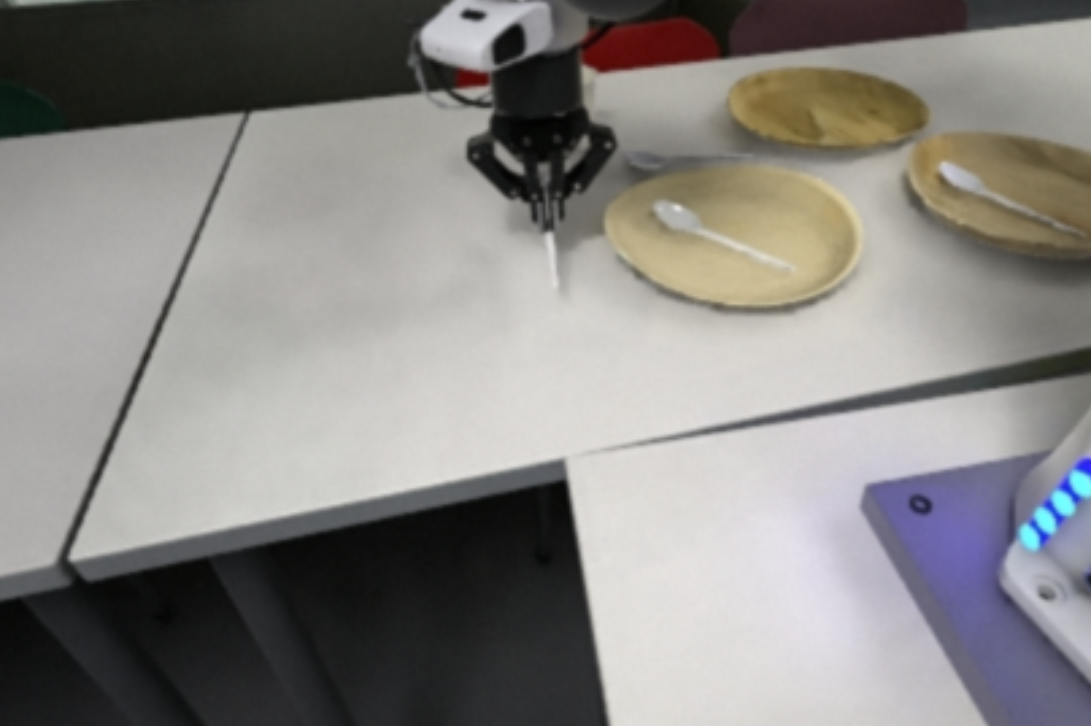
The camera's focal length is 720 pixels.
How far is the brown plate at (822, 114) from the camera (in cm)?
93.7
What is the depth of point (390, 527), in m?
1.339
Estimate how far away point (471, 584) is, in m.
1.241
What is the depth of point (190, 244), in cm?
74.3
